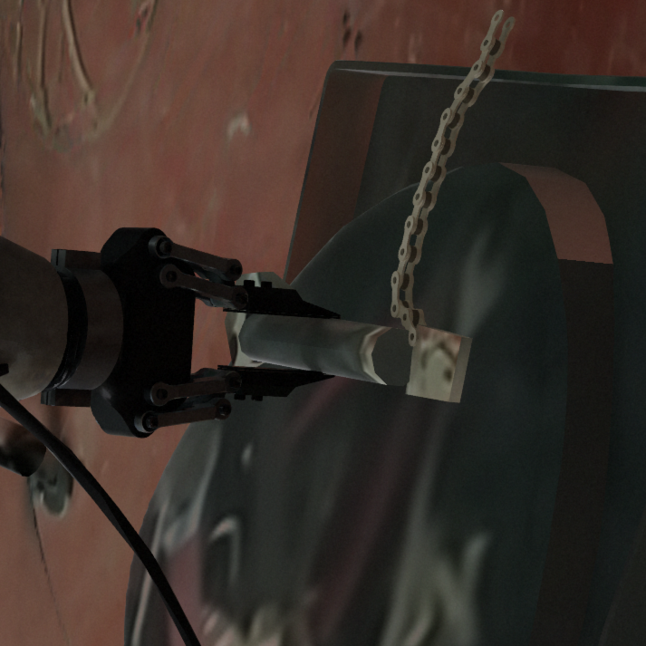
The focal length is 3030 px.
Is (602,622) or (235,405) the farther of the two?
(235,405)

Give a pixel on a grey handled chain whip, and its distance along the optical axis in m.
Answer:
(337, 342), 1.373 m

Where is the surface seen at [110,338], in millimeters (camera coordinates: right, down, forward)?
(-91, 7, 1304)

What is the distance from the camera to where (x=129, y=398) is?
4.364 ft

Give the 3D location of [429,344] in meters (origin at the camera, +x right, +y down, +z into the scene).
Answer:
(0.046, 0.010, 1.325)

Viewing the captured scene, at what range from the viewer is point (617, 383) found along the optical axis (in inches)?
53.00

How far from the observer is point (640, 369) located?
1.33 metres

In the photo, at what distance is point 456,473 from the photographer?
1.41 metres

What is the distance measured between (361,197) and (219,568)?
0.22m

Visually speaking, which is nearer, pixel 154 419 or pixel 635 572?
pixel 635 572

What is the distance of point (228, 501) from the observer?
166.2 cm

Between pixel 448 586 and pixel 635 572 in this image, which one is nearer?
pixel 635 572

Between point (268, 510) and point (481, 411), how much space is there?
0.795 feet

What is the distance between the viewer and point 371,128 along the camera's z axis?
1604 mm

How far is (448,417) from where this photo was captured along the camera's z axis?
142.4cm

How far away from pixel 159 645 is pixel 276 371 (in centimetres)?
40.0

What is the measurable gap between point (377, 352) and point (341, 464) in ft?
0.65

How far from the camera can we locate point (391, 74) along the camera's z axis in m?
1.57
